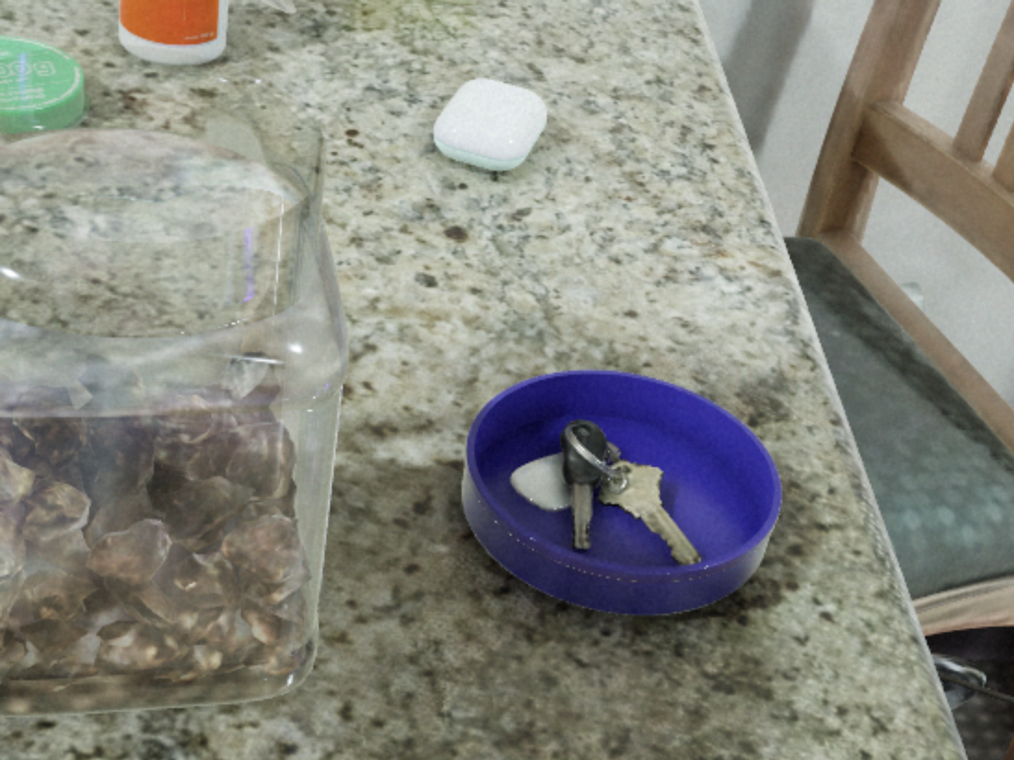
How wide is the white case, for grasping purposes, in m? Just the number.
=> 0.046
In this image, which is closer: the keys located at [590, 466] or the white case?
=> keys
How far from the keys located at [590, 466] is the white case located at [464, 132], in m? Just the number.
=> 0.233
